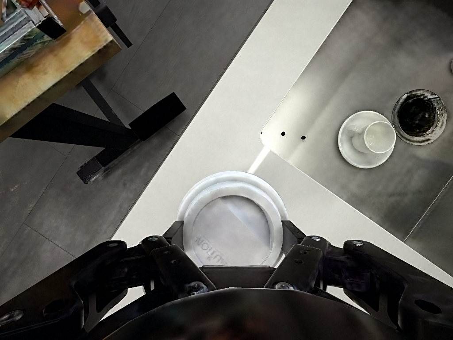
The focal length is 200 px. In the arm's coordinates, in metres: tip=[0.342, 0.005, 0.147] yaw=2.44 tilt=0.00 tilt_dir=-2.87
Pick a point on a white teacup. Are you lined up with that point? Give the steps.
White teacup: at (373, 134)
Spot straight below the gripper: (229, 202)
Offset right in the image ≈ 0.309 m
Offset up in the image ≈ 0.113 m
Image right, in the arm's axes = (cos(yaw), sin(yaw)) = (cos(2.44), sin(2.44)) = (-0.764, 0.645)
Image up, in the arm's axes = (-sin(yaw), cos(yaw)) = (-0.645, -0.764)
Move = offset right × image right + offset up × image up = 0.309 × (-0.764, 0.645) + 0.113 × (-0.645, -0.764) = (-0.309, 0.113) m
Goal = tip + move = (0.342, 0.005) + (-0.309, 0.113) = (0.033, 0.118) m
Length of the move = √((-0.309)² + 0.113²) = 0.329 m
Lined up (within 0.02 m)? 0.329 ≥ 0.02, so no
